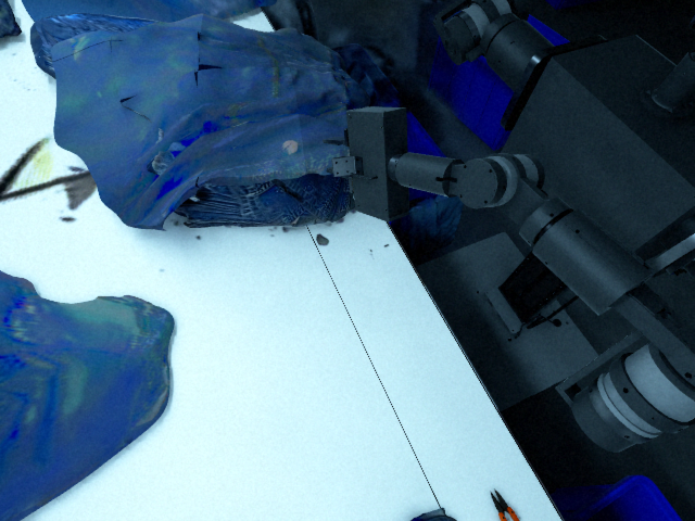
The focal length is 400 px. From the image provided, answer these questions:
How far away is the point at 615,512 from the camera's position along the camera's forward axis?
117.4cm

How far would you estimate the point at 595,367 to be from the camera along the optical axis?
41.6 centimetres

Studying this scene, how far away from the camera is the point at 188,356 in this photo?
701 millimetres

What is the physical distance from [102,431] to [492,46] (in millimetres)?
933

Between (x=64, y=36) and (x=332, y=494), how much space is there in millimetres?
1208

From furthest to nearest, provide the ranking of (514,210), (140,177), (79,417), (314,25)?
(314,25) → (140,177) → (79,417) → (514,210)

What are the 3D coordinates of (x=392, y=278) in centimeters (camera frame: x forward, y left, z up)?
(80.0, -9.1, -3.6)

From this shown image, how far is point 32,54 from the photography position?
1.084 meters

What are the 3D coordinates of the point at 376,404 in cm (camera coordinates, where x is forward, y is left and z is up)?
(67.8, -4.9, -24.6)

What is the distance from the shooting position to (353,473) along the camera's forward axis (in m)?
0.624

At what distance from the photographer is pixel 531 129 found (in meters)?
0.670

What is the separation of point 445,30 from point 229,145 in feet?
1.578

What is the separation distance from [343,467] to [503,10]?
86.4 centimetres

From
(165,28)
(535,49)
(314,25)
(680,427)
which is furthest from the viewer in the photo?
(314,25)

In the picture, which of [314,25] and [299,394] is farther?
[314,25]

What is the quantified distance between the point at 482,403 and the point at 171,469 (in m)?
0.519

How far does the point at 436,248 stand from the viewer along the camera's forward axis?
1.692 m

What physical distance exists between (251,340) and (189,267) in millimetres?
203

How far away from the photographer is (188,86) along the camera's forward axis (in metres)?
0.762

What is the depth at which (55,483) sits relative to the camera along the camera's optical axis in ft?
1.891

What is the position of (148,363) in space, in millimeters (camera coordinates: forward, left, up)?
(669, 336, -173)

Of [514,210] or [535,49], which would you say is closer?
[514,210]
